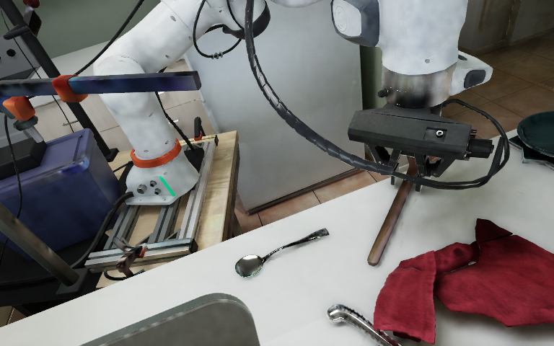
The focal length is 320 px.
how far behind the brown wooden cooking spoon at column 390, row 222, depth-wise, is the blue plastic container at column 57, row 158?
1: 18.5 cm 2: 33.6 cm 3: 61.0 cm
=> 2
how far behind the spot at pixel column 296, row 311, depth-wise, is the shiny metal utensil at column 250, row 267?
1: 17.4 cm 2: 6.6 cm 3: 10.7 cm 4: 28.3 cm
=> 2
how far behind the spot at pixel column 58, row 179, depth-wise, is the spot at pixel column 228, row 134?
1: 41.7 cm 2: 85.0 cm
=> 1
